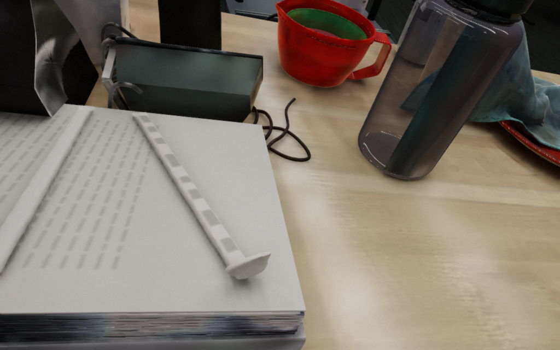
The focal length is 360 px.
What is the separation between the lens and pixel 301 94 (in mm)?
488

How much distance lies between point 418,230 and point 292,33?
0.942ft

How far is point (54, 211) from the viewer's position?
0.207 meters

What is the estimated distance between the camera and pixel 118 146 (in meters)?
0.278

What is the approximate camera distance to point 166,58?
13.91 inches

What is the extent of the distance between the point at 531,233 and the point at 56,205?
439 mm

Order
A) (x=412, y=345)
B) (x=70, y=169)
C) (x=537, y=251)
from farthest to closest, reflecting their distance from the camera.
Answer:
(x=537, y=251) → (x=412, y=345) → (x=70, y=169)

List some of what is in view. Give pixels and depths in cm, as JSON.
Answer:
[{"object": "red bowl", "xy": [327, 68], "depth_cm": 47.9}, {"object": "light grey strip", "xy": [36, 189], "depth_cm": 20.9}, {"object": "black cable", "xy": [256, 112], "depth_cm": 42.1}, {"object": "water bottle", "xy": [403, 117], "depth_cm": 35.4}]

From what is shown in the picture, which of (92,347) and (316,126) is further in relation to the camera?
(316,126)

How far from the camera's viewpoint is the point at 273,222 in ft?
0.772

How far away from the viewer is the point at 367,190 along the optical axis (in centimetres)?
37.8

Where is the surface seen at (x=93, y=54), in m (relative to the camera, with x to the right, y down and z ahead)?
(-0.218, -0.141, 0.421)

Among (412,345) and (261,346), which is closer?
(261,346)

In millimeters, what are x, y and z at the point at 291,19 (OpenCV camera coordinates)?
(14, -197, 456)

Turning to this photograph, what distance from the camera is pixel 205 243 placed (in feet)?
0.683

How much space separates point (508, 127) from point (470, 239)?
230 millimetres

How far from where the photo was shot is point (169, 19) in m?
0.393

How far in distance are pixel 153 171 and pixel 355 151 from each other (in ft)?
0.798
